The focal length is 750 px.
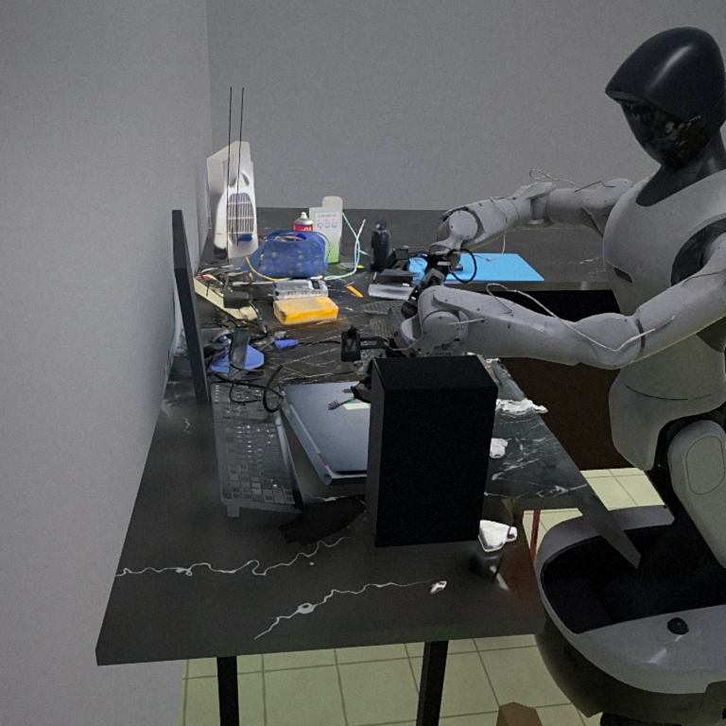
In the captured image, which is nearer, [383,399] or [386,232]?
[383,399]

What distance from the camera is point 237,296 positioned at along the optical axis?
210.4 centimetres

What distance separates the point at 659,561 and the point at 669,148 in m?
1.134

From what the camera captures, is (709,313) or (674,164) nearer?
(709,313)

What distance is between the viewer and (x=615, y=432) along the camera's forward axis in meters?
1.754

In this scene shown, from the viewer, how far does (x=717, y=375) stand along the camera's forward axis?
1589 millimetres

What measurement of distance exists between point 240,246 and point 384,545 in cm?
160.2

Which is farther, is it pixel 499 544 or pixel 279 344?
pixel 279 344

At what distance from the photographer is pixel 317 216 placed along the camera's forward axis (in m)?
2.577

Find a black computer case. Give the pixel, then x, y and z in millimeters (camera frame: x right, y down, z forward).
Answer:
(451, 433), at (140, 111, 1182)

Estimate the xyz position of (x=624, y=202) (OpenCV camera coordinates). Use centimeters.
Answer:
(55.0, -33.7, 157.6)

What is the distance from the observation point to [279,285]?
2.290 m

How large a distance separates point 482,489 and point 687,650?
33.78 inches

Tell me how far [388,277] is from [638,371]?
102.2 centimetres

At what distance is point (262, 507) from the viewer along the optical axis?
1316 mm

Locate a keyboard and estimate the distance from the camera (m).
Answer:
(260,481), 1.375 m

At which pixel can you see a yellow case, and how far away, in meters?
(309, 307), 2.142 meters

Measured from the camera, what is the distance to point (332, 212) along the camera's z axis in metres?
2.591

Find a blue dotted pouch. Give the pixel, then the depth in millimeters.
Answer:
[267, 259], 2430 millimeters

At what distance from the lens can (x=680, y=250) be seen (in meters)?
1.415

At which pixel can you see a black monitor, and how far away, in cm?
(184,287), 141.5 cm

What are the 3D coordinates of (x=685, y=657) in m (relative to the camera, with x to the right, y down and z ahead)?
(0.739, 0.674, 1.714)
